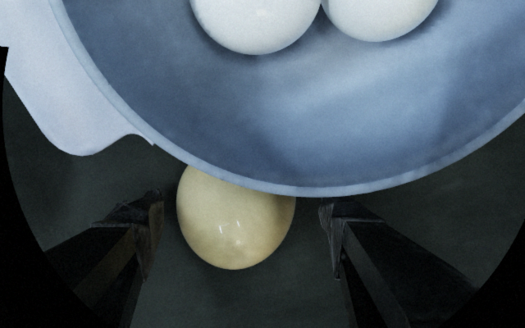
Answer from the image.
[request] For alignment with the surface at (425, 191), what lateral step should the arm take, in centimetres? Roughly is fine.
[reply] right 7 centimetres
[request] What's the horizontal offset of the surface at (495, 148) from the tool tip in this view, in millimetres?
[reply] right 91 millimetres
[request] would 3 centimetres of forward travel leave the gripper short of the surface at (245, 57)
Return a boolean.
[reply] false
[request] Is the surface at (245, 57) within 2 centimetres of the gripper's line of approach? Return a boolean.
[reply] false
